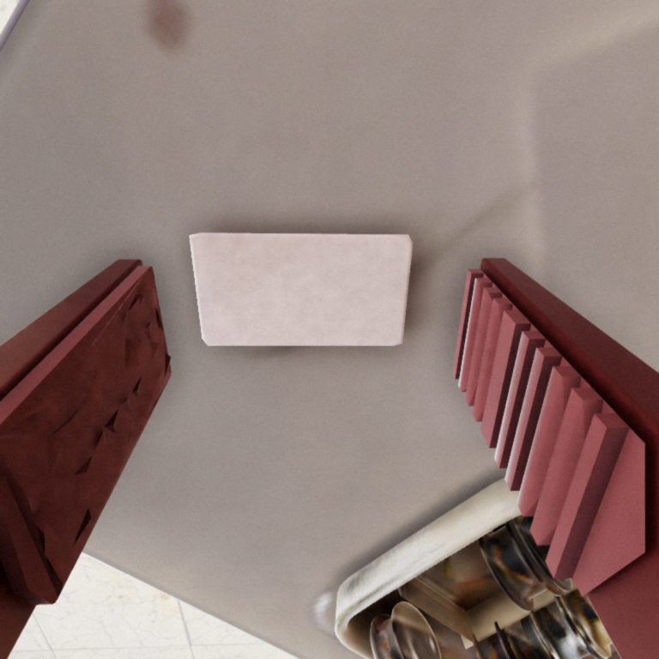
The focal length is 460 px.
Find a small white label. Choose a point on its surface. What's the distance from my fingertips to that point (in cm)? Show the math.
Where the fingertips would meet: pixel (314, 321), depth ≈ 8.0 cm
Small white label: pixel (275, 270), depth ≈ 8.9 cm
Forward = object depth - fingertip depth = 8.9 - 8.0 = 0.9 cm
Right of the fingertips ≈ -0.8 cm
Down from the fingertips ≈ -1.0 cm
Total distance = √(forward² + right² + down²) = √(0.9² + (-0.8)² + (-1.0)²) = 1.6 cm
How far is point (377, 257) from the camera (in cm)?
8.8
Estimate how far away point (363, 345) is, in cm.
9.7
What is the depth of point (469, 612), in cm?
14.1
